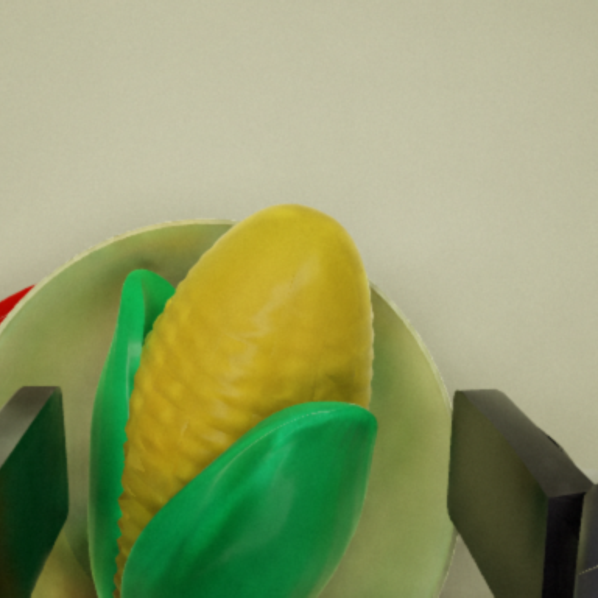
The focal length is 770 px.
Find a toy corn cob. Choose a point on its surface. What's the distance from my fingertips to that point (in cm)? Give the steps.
Where the fingertips would meet: pixel (259, 437), depth ≈ 12.6 cm
Toy corn cob: pixel (240, 494), depth ≈ 10.3 cm
Ahead = object depth - fingertip depth = 10.3 - 12.6 = -2.3 cm
Right of the fingertips ≈ -0.3 cm
Down from the fingertips ≈ 0.3 cm
Straight-line distance = √(ahead² + right² + down²) = √((-2.3)² + (-0.3)² + 0.3²) = 2.3 cm
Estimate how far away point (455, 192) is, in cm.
18.5
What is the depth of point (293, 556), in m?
0.105
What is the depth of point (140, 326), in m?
0.122
